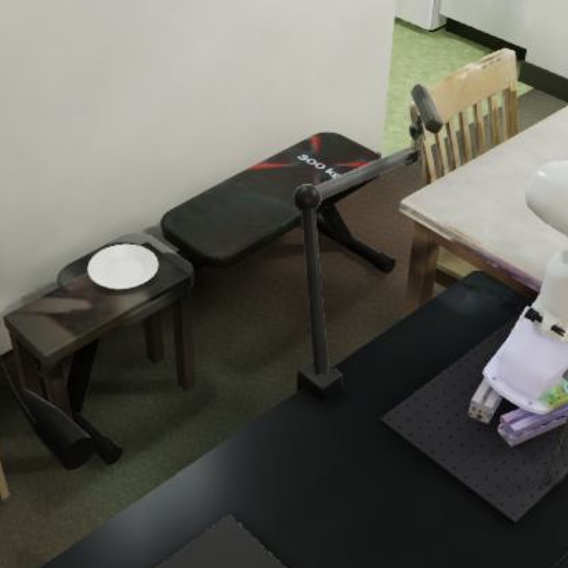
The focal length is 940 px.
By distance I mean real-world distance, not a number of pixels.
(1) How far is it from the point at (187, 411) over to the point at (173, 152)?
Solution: 0.77 metres
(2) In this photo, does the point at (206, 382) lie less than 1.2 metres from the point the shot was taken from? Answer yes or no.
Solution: no
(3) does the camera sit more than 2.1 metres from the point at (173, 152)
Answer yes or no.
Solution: yes
